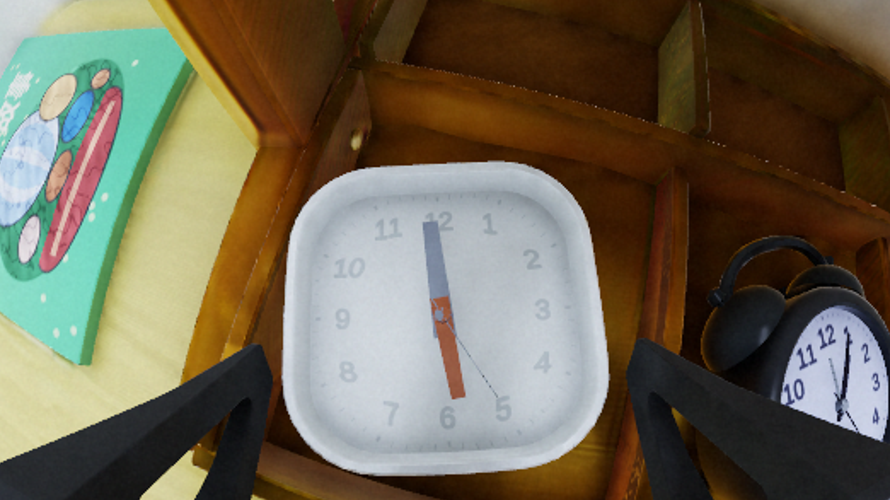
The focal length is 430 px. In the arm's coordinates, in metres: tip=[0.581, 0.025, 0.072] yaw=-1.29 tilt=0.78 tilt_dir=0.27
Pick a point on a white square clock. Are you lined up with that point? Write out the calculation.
White square clock: pixel (502, 350)
Spot straight below the gripper: (449, 367)
Gap right in the image ≈ 0.015 m
Gap up in the image ≈ 0.004 m
Image right, in the arm's axes = (cos(yaw), sin(yaw)) = (cos(-1.29), sin(-1.29)) = (0.277, -0.961)
Image up, in the arm's axes = (-sin(yaw), cos(yaw)) = (0.961, 0.277)
Move = gap right × image right + gap up × image up = 0.015 × (0.277, -0.961) + 0.004 × (0.961, 0.277) = (0.008, -0.013) m
Goal = tip + move = (0.581, 0.025) + (0.008, -0.013) = (0.589, 0.012) m
Length of the move = √(0.008² + (-0.013)²) = 0.015 m
Lined up (within 0.02 m)? 0.015 < 0.02, so yes
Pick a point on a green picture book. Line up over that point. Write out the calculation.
Green picture book: pixel (29, 234)
Spot straight below the gripper: (449, 367)
Gap right in the image ≈ -0.229 m
Gap up in the image ≈ 0.048 m
Image right, in the arm's axes = (cos(yaw), sin(yaw)) = (cos(-1.29), sin(-1.29)) = (0.277, -0.961)
Image up, in the arm's axes = (-sin(yaw), cos(yaw)) = (0.961, 0.277)
Move = gap right × image right + gap up × image up = -0.229 × (0.277, -0.961) + 0.048 × (0.961, 0.277) = (-0.017, 0.233) m
Goal = tip + move = (0.581, 0.025) + (-0.017, 0.233) = (0.564, 0.258) m
Length of the move = √((-0.017)² + 0.233²) = 0.234 m
Lined up before the move (within 0.02 m)? 0.234 ≥ 0.02, so no
